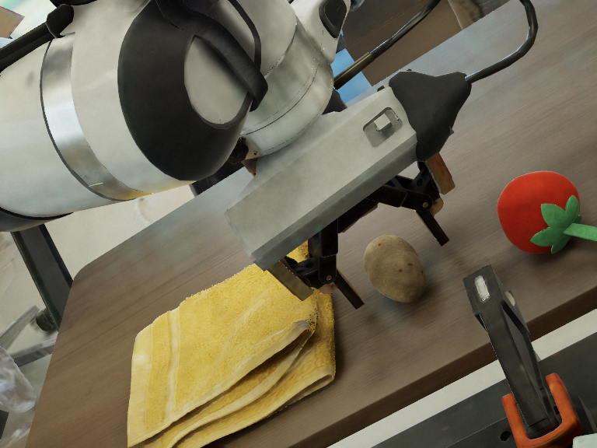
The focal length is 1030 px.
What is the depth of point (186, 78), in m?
0.476
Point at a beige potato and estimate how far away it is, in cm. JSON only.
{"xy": [398, 264], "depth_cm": 70.9}
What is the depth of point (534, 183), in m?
0.654
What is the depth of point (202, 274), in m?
0.954
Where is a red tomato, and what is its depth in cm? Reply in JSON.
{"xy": [550, 212], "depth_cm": 64.4}
